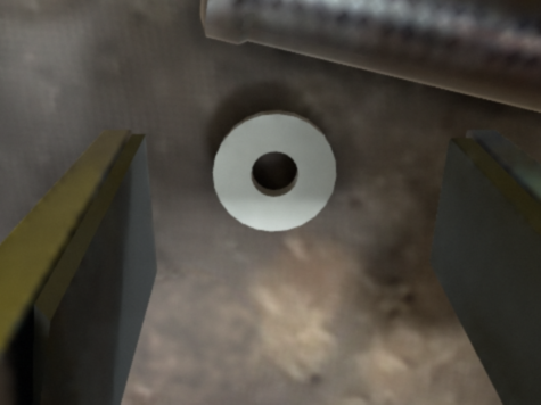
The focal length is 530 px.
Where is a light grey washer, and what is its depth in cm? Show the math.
Location: (231, 153)
Edges: (213, 170), (335, 170)
Span in pixels = 335 - 213 = 122 px
Real span ≈ 2.6 cm
Distance from the camera = focal length * real span / span in pixels = 530 * 2.6 / 122 = 11.3 cm
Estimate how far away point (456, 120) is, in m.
0.12
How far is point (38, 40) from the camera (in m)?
0.11
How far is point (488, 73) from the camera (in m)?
0.09
